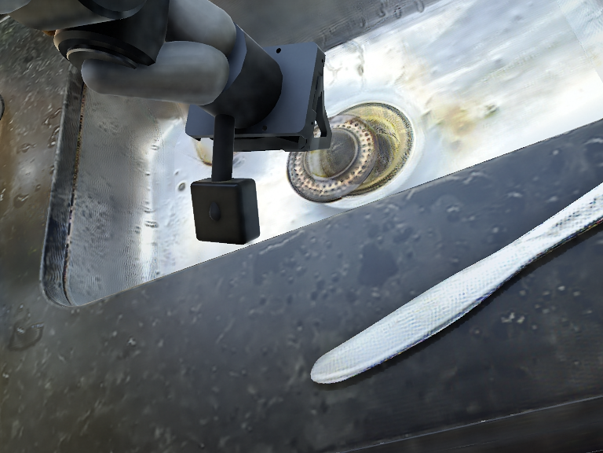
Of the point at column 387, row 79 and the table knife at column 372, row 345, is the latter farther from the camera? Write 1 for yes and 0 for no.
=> 0
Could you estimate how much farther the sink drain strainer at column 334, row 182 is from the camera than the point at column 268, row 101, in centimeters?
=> 11.4 centimeters
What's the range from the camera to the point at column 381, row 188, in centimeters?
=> 46.9 centimeters
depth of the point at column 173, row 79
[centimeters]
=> 32.6 centimeters
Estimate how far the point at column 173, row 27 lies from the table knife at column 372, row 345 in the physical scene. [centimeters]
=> 21.6 centimeters
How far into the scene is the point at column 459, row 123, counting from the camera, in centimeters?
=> 46.1 centimeters
